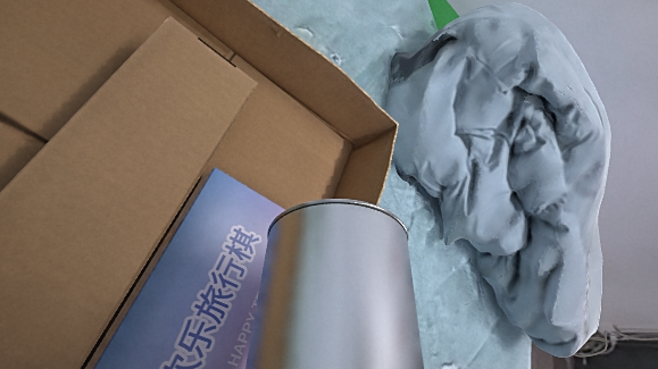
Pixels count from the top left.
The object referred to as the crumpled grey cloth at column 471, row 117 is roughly 483 mm long.
